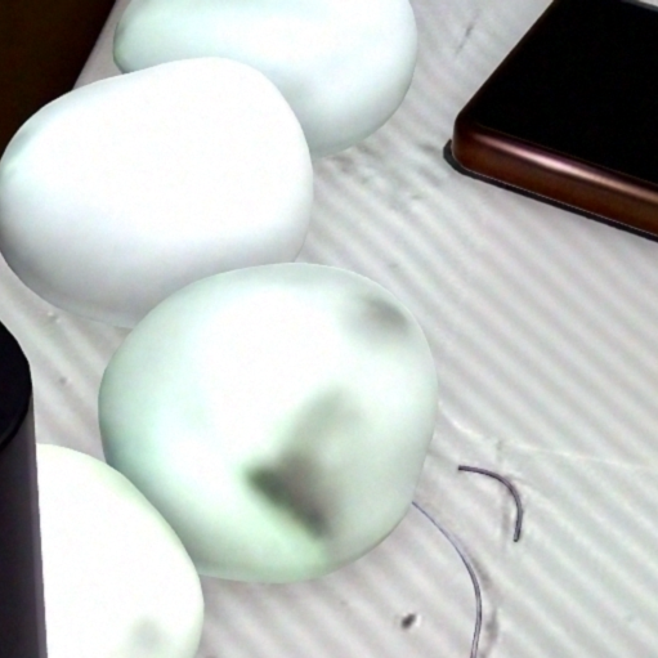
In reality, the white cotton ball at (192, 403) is 5.4 centimeters wide.
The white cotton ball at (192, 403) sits 26.3 centimeters from the camera.
